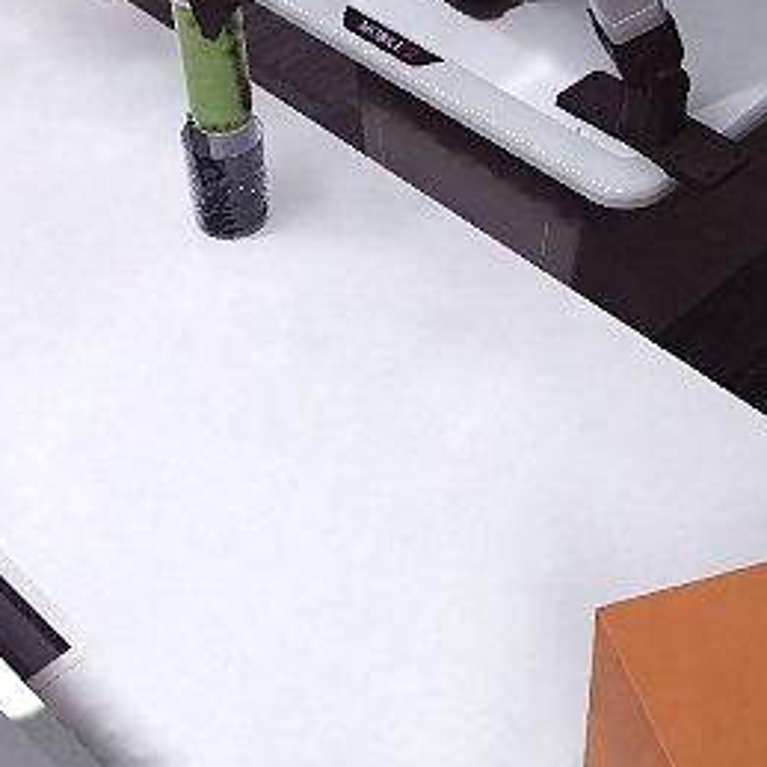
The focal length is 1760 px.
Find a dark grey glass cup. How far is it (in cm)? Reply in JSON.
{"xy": [229, 193], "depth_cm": 160.6}
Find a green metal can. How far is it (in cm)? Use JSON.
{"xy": [229, 63], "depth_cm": 152.1}
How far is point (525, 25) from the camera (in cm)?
186.7
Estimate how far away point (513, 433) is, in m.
1.461
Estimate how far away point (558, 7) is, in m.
1.887
